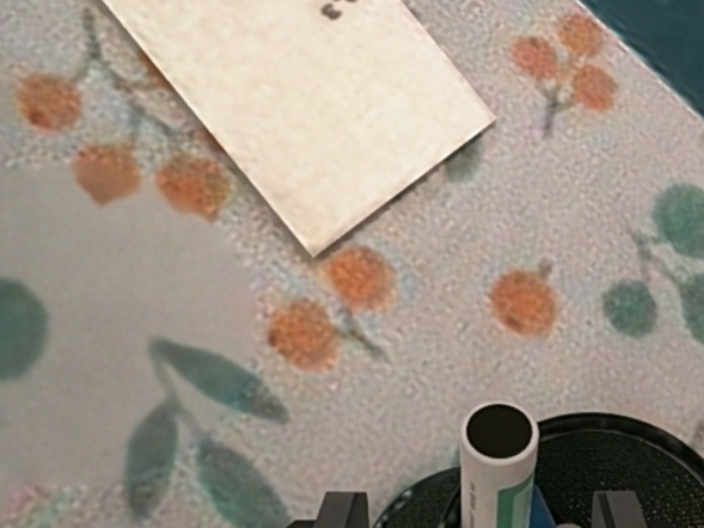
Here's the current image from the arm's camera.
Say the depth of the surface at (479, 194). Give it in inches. About 14.0 inches from the camera.
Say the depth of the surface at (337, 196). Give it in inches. About 13.4 inches from the camera.
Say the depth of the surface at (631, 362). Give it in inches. About 13.7 inches from the camera.
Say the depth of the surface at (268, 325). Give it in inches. About 12.8 inches from the camera.
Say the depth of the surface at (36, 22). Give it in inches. About 13.5 inches from the camera.
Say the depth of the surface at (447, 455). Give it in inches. About 12.7 inches from the camera.
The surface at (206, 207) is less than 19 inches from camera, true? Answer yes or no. yes
